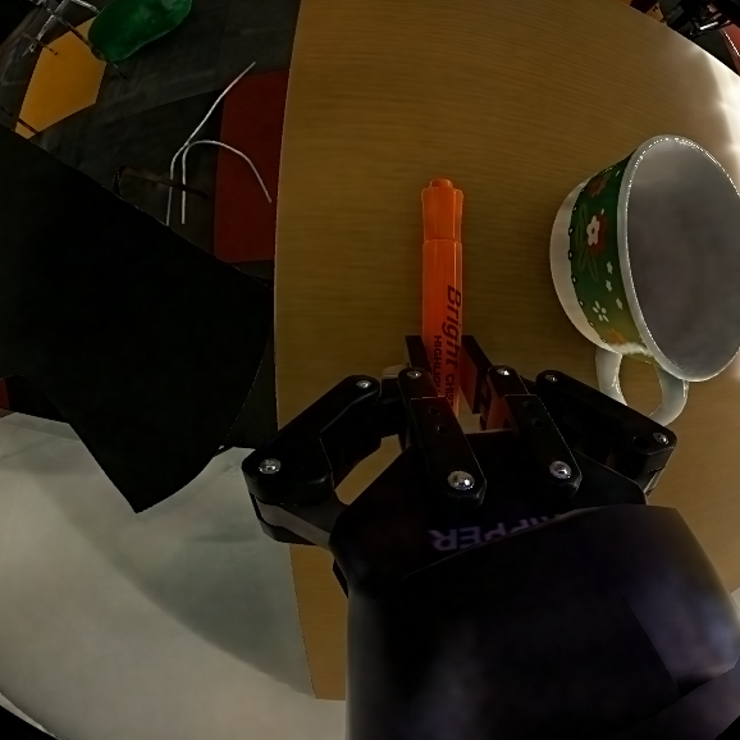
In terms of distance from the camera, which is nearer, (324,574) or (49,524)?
(324,574)

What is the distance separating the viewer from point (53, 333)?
0.482 metres

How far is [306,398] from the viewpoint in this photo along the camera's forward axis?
8.35 inches

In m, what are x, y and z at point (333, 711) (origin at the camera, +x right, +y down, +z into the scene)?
(-0.042, 0.391, 0.272)

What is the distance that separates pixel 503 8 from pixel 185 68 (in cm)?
119.1

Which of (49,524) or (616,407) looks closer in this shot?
(616,407)

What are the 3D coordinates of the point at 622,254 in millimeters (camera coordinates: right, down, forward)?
(96, -43, 106)

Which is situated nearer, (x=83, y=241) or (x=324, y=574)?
(x=324, y=574)

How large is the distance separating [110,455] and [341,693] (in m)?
0.529

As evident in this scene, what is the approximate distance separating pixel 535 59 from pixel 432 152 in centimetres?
12.4

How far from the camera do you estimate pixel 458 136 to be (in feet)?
0.590

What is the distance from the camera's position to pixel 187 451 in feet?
1.711

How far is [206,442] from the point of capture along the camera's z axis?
519 mm

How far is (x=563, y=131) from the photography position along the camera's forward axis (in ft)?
0.578

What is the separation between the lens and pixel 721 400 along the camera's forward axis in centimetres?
21.6

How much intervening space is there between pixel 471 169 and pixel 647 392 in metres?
0.207

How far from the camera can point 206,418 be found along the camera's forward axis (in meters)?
0.512

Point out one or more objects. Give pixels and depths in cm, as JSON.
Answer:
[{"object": "chair", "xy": [109, 357], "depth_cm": 52.1}, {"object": "white green cup", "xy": [679, 242], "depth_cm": 15.8}]
